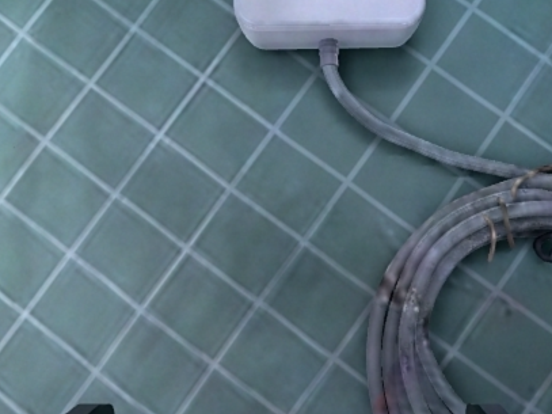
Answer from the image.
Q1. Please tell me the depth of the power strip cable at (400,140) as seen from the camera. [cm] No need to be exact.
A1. Relative to the camera, the power strip cable at (400,140) sits at a depth of 19 centimetres.

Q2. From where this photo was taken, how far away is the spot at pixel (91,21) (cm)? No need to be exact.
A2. From where the picture was taken, the spot at pixel (91,21) is about 22 centimetres away.

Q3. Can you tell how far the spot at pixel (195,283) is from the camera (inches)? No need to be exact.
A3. Looking through the camera, the spot at pixel (195,283) is about 8 inches away.

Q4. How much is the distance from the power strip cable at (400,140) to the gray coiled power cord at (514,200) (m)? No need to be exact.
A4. The 3D distance between the power strip cable at (400,140) and the gray coiled power cord at (514,200) comes to 0.06 metres.

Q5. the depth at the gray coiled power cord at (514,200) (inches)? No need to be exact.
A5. The gray coiled power cord at (514,200) lies at roughly 7 inches from the camera.

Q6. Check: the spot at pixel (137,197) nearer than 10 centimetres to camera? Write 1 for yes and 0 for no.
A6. 0

